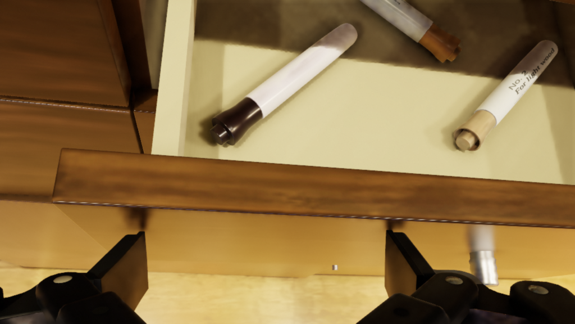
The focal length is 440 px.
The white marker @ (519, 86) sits 29.4cm from the camera.
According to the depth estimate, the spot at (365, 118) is 28.0cm from the camera.
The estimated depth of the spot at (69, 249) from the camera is 75.7cm.
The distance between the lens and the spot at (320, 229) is 15.4cm.
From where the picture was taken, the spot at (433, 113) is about 29.2cm away.
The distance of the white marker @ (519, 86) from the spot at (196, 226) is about 24.8cm.
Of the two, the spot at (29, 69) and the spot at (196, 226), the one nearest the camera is the spot at (196, 226).
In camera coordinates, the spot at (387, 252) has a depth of 15.2cm.
